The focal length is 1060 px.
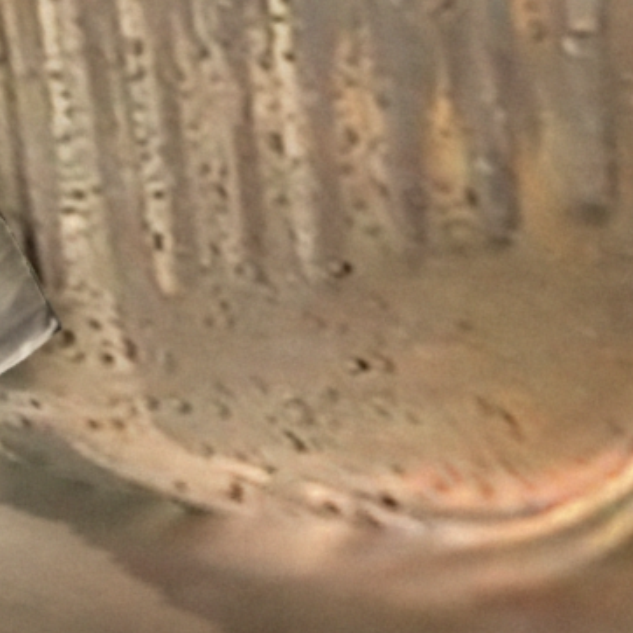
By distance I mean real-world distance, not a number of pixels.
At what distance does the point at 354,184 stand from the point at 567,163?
0.174 ft

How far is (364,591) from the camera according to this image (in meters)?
0.258

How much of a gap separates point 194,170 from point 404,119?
2.36 inches

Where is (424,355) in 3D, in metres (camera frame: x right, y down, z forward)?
(0.026, 0.009, 0.265)

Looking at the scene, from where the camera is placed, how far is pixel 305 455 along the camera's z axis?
280mm

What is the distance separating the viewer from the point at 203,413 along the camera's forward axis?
294mm

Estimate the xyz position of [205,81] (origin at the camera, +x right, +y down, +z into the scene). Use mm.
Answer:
(-29, -61, 271)

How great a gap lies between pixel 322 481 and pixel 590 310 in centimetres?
8.1

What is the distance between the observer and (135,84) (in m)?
0.278

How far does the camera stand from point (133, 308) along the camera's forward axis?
0.296 m

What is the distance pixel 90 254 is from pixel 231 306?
4.5 cm

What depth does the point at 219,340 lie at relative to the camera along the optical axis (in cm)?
28.9

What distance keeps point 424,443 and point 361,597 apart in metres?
0.039

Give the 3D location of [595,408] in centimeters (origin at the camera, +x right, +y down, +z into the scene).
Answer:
(6.3, 2.0, 24.4)

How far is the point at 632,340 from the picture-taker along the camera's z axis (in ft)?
0.789

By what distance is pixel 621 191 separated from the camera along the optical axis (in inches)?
9.28

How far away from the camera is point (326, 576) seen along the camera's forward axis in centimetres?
26.5

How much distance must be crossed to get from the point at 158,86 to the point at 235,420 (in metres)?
0.092
